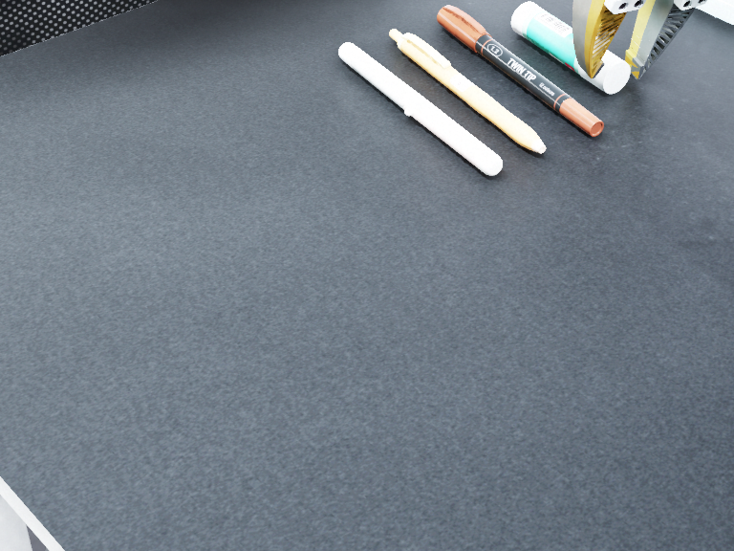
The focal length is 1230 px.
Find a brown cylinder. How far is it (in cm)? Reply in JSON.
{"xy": [596, 125], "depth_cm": 63.2}
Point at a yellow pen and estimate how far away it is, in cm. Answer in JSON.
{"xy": [443, 68], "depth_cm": 66.5}
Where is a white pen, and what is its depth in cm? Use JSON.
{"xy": [368, 65], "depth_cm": 66.8}
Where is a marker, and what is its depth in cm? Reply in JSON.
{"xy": [541, 85], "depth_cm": 65.6}
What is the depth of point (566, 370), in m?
0.500
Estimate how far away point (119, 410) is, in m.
0.478
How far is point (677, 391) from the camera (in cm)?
49.1
